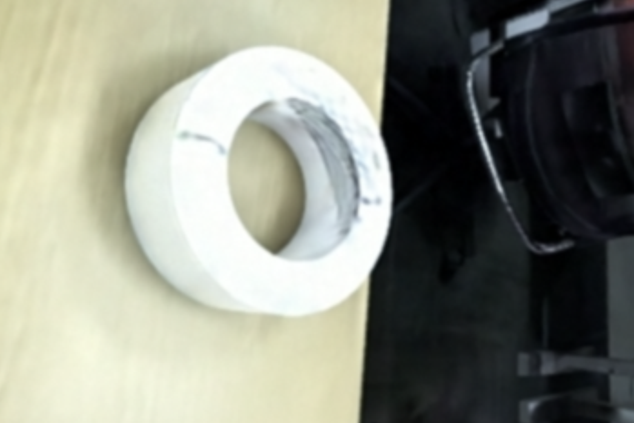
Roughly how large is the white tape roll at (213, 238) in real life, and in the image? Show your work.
Real size ≈ 13.7 cm
Edge pixels: (125, 181), (390, 181)
Size in pixels = 390 − 125 = 265 px
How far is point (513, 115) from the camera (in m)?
1.16
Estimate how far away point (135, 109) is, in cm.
24.5
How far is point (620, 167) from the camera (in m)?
1.12
